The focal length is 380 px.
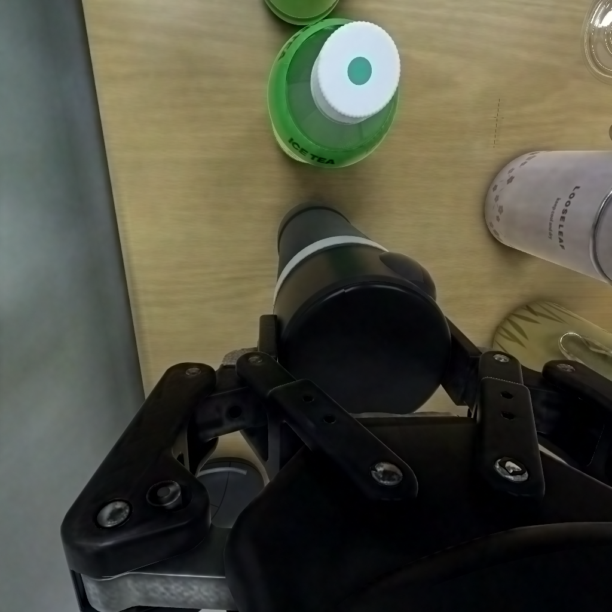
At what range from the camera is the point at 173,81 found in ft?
1.020

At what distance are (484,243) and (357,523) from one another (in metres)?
0.367

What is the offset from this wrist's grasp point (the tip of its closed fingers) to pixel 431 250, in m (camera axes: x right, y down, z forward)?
(0.104, -0.065, 0.204)

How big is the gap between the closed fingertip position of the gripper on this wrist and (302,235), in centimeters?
7.1

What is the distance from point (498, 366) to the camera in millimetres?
120

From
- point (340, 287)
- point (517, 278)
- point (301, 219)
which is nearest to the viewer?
point (340, 287)

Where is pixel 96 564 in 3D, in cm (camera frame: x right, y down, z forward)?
(-3.5, 4.3, 6.3)

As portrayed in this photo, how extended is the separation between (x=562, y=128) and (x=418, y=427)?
0.375 meters

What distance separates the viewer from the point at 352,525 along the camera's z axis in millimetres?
68

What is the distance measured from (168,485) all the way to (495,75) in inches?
15.37

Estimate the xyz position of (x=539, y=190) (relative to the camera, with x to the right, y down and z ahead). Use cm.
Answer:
(17.8, -8.8, 29.1)

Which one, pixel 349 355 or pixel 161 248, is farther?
pixel 161 248

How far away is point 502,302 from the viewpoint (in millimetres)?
405

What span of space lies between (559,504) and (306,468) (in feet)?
0.162

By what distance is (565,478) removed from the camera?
0.080 metres

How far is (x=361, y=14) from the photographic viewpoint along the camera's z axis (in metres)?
0.303

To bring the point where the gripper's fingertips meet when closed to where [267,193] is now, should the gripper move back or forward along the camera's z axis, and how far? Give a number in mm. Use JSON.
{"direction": "forward", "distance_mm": 174}

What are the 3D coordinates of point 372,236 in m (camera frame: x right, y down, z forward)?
(0.064, -0.067, 0.369)

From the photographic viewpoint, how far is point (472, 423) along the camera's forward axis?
0.096m

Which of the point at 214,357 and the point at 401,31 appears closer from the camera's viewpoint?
the point at 401,31

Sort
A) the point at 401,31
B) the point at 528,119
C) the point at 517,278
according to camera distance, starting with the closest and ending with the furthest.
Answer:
the point at 401,31
the point at 528,119
the point at 517,278

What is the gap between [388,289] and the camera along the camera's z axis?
0.426ft

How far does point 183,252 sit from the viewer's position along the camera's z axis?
36.2 centimetres

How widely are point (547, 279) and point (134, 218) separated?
41.4 centimetres

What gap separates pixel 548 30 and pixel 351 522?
411 mm

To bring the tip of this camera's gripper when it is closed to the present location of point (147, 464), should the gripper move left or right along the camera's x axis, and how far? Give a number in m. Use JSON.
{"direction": "left", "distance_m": 0.052}

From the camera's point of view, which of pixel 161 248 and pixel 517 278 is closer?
pixel 161 248
